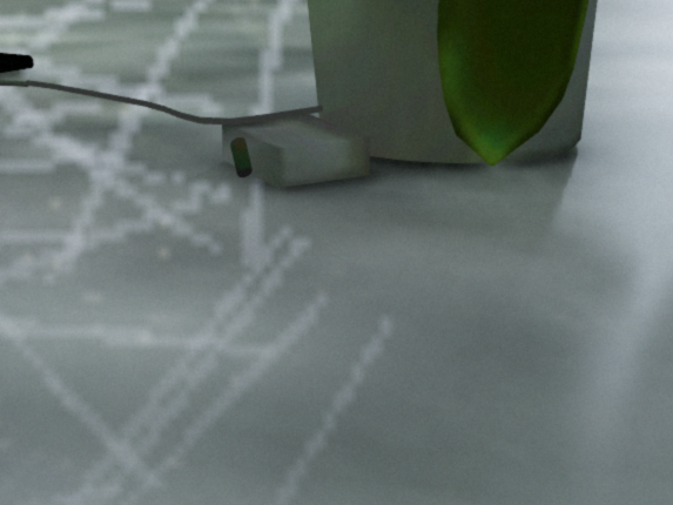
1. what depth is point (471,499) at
Approximately 28.4 centimeters.
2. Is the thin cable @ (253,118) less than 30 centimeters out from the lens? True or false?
False.
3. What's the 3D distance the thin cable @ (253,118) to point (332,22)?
Approximately 5.8 centimeters.
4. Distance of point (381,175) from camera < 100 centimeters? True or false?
True.
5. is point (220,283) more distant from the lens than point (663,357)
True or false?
True.
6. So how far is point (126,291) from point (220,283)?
Approximately 2.9 centimeters.
